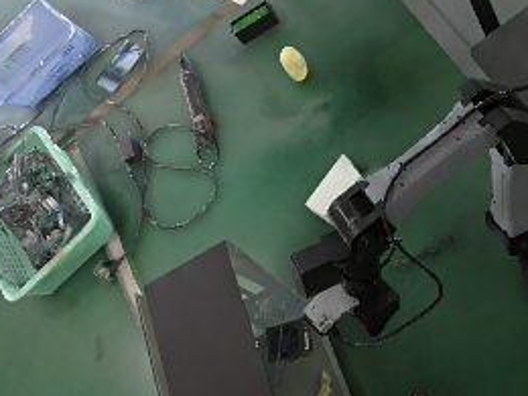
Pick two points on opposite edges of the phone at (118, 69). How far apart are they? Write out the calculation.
Real span ≈ 14.1 cm
Edges: (104, 89), (137, 44)
Span in the image = sqrt((137 - 104)^2 + (89 - 44)^2) = 56 px
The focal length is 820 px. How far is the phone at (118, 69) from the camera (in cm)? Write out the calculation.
Distance = focal length * real span / span in the image = 820 * 14.1 / 56 = 206.5 cm
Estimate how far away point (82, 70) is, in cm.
213.8
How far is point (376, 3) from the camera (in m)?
1.789
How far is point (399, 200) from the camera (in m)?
1.071
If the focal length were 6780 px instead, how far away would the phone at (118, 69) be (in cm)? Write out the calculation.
Distance = focal length * real span / span in the image = 6780 * 14.1 / 56 = 1707.1 cm
